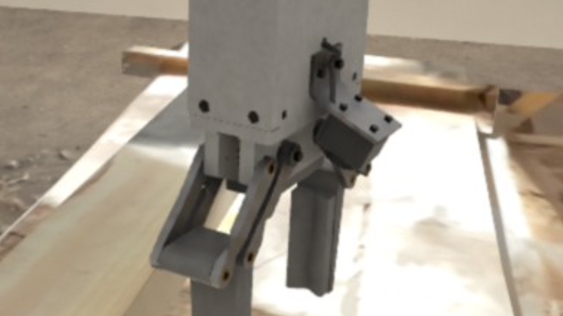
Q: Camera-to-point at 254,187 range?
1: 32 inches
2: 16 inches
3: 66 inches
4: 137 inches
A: 2
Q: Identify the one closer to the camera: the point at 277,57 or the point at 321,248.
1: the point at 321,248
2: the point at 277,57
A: 2
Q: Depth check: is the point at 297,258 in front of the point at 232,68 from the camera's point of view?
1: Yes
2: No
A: 2
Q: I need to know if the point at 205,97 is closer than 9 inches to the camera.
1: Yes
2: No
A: 2
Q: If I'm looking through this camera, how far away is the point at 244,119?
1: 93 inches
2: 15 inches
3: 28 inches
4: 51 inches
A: 2
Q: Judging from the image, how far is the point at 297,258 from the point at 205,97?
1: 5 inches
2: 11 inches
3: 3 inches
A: 1
